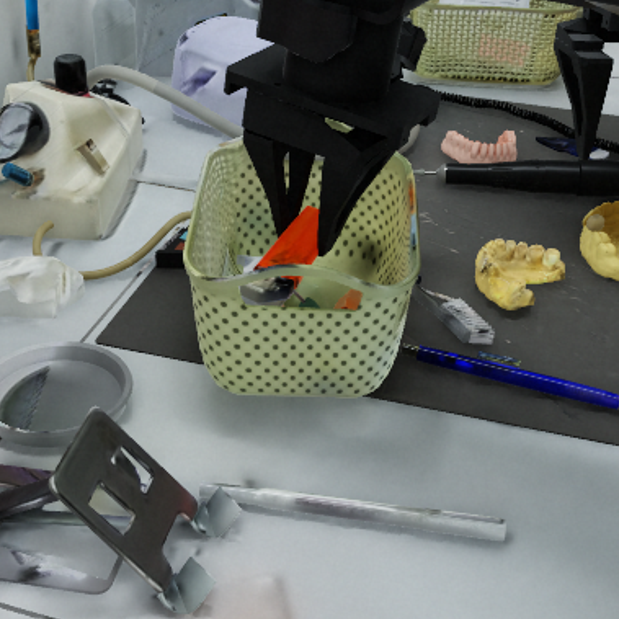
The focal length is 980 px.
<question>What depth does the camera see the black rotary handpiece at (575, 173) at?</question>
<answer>0.756 m</answer>
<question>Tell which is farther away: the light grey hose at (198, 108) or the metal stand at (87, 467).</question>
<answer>The light grey hose</answer>
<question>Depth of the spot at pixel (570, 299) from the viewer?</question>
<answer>0.641 m</answer>
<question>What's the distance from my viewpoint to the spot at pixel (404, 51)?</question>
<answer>0.579 m</answer>
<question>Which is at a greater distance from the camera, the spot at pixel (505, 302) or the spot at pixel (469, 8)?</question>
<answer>The spot at pixel (469, 8)</answer>
